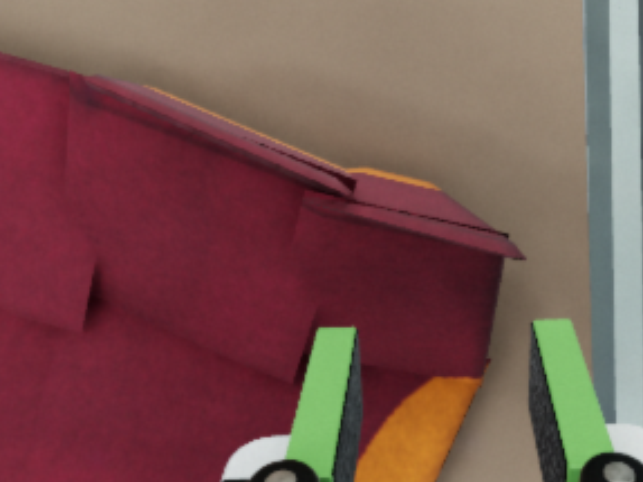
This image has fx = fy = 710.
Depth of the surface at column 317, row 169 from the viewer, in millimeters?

186 mm from the camera.

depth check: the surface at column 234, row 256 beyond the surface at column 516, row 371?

no

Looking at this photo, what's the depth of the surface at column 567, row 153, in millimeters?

Maybe 244 mm.

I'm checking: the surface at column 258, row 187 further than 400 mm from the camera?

no

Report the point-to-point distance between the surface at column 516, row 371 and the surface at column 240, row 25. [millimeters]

My estimate is 152 mm.

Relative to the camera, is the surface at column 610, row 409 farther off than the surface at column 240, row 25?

yes

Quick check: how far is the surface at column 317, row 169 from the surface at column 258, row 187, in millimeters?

Straight line: 17 mm.

